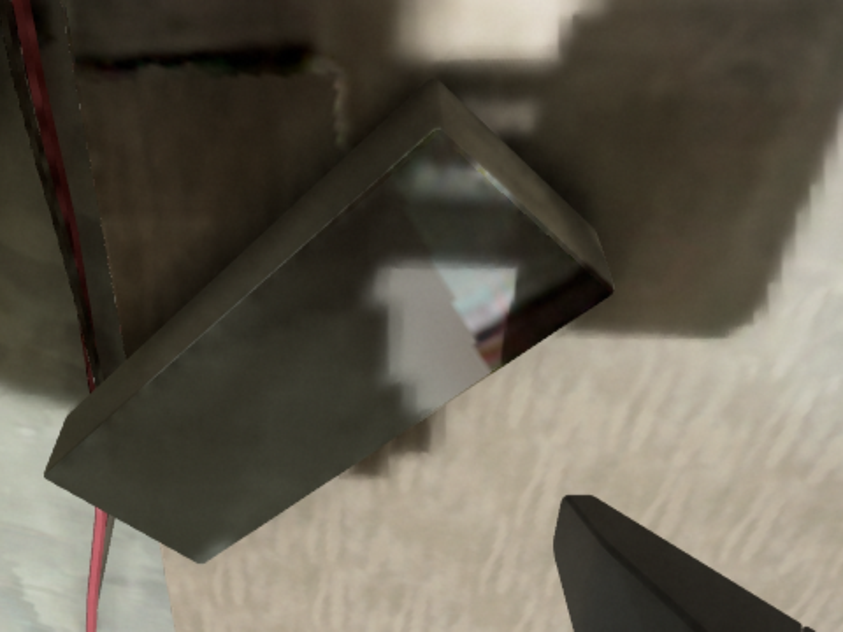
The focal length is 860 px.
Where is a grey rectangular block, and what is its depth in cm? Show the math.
Pixel: (329, 351)
Endpoints: (233, 260), (396, 435)
Size in the image = √((396 - 233)² + (435 - 260)²) = 239 px
Physical size ≈ 4.4 cm
Depth = focal length × physical size / size in the image = 860 × 4.4 / 239 = 15.8 cm
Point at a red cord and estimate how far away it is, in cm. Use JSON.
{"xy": [51, 151], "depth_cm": 17.0}
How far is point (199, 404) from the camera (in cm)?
15.9
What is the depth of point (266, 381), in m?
0.15
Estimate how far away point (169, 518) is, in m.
0.18
